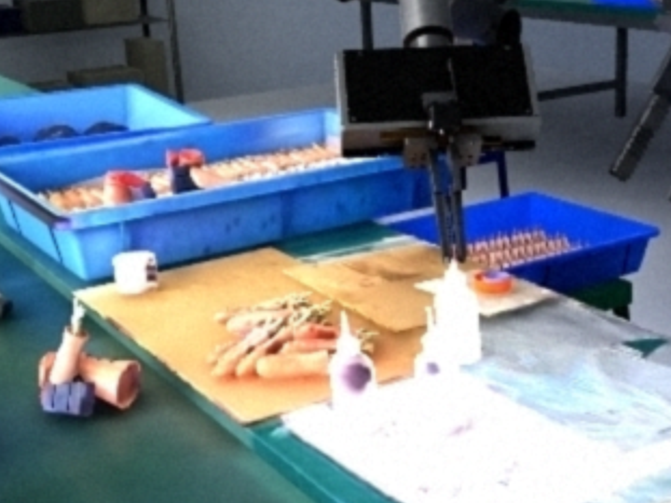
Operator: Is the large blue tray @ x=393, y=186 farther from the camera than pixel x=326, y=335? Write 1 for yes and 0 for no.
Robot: 1
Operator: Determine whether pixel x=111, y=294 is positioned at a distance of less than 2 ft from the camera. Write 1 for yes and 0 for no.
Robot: 0
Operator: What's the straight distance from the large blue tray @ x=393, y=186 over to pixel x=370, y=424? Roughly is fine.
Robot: 2 ft
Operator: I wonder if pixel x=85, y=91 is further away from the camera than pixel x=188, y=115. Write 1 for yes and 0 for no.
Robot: 1
